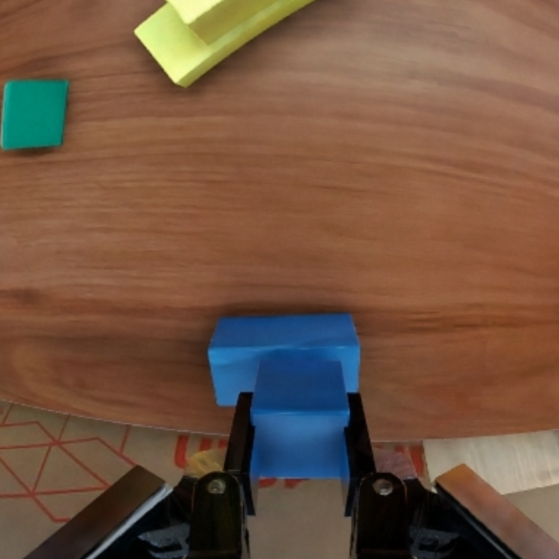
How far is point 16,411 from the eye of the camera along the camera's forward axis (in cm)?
22.0

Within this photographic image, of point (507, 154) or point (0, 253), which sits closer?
point (507, 154)

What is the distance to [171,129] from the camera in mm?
143

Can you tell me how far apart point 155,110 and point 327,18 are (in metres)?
0.08

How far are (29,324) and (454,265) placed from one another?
22.0 cm

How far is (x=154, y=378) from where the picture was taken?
0.19 m

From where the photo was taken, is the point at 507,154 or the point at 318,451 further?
the point at 507,154

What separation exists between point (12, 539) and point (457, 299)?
282mm

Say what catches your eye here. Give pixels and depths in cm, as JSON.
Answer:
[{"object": "long yellow block", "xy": [171, 46], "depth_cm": 11.7}]

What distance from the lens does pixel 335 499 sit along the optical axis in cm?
19.2

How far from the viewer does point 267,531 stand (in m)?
0.17

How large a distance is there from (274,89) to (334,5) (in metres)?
0.04

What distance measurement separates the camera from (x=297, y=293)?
16.7 cm

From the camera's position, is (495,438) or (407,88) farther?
(495,438)

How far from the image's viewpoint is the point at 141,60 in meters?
0.13

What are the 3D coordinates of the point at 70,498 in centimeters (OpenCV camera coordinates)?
(-12.8, 12.8, 17.8)

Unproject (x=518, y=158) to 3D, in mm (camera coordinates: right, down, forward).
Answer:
(105, -56, 140)

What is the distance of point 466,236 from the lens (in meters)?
0.15
